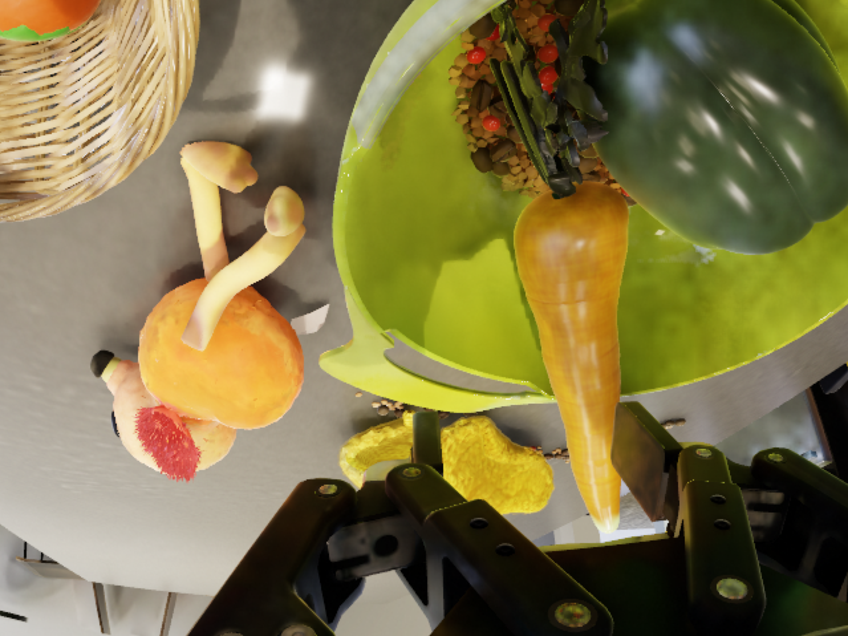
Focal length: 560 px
tool tip to the orange vegetable at (555, 250) along axis = 0.3 in
tool tip to the point at (348, 418) along axis = 10.2 in
tool tip to the point at (238, 381) along axis = 3.0 in
